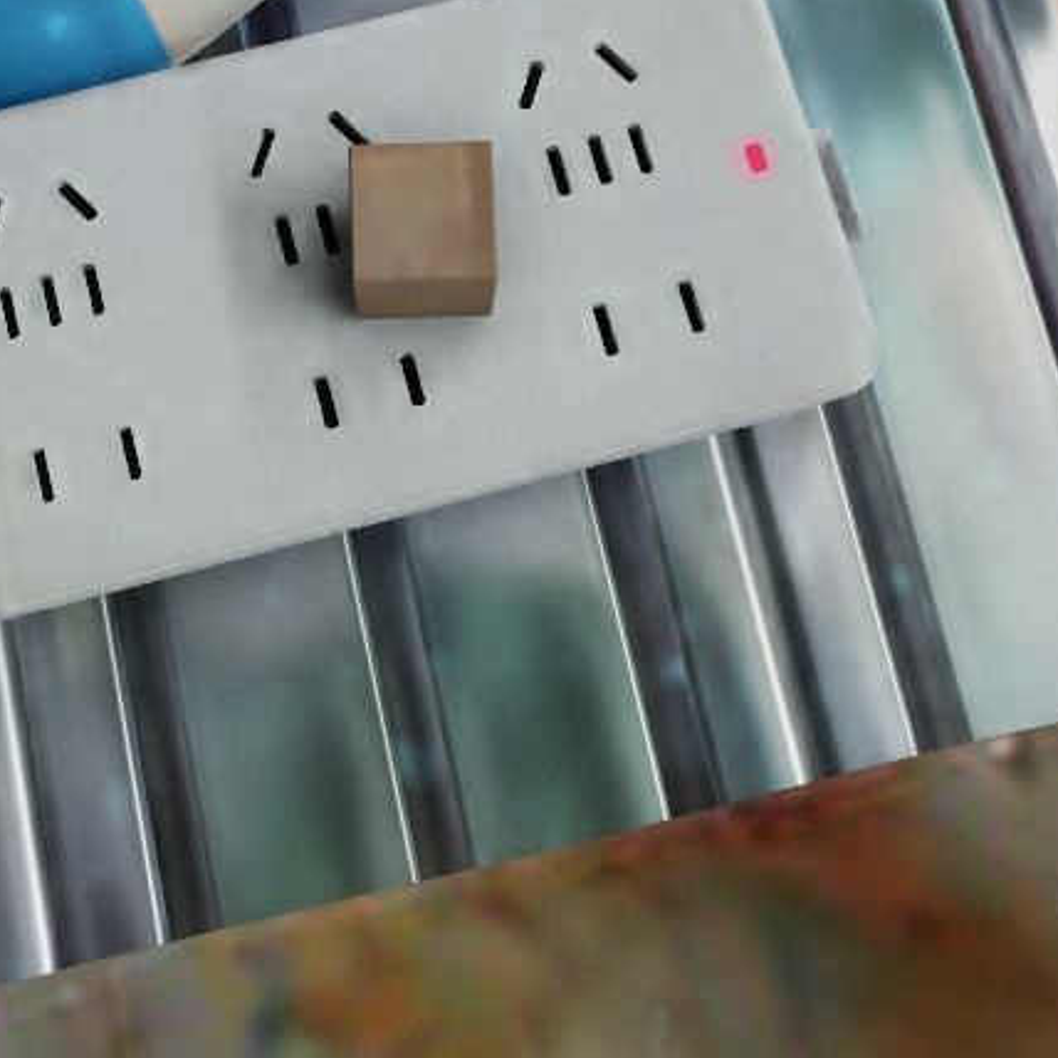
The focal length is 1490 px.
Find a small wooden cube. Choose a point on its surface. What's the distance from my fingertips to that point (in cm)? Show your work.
Where the fingertips would meet: at (416, 623), depth ≈ 12.0 cm
Small wooden cube: at (411, 253), depth ≈ 19.8 cm
Forward = object depth - fingertip depth = 19.8 - 12.0 = 7.8 cm
Right of the fingertips ≈ -0.1 cm
Down from the fingertips ≈ -3.8 cm
Total distance = √(forward² + right² + down²) = √(7.8² + (-0.1)² + (-3.8)²) = 8.7 cm
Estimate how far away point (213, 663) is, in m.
0.24
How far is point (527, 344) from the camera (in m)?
0.22
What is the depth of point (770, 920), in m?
0.23
